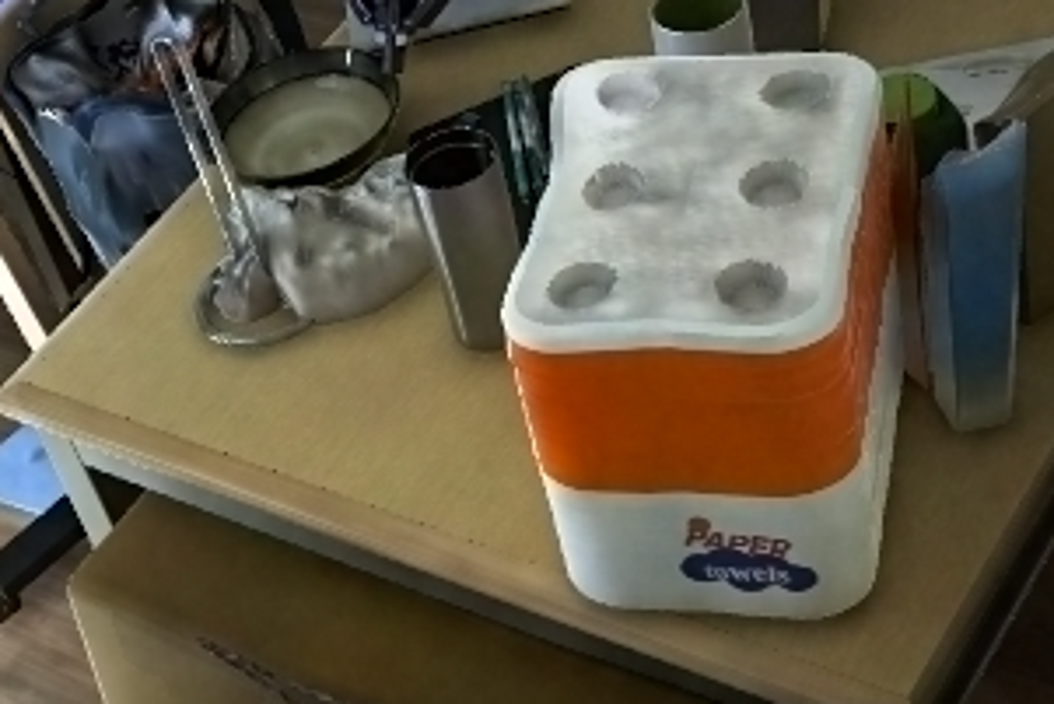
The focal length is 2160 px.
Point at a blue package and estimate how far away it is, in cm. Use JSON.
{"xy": [982, 204], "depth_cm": 149.7}
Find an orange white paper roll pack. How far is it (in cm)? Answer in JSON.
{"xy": [768, 373], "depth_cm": 139.1}
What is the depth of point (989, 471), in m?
1.62
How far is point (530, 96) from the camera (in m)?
2.06
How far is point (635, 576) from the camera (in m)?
1.58
